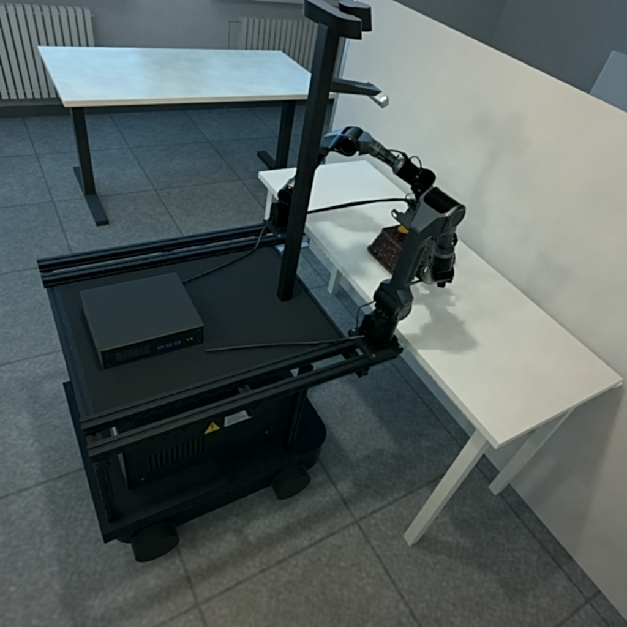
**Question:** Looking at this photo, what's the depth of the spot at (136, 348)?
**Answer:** 1.22 meters

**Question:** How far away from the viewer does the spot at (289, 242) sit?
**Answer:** 1.37 meters

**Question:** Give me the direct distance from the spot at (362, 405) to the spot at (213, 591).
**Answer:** 0.95 meters

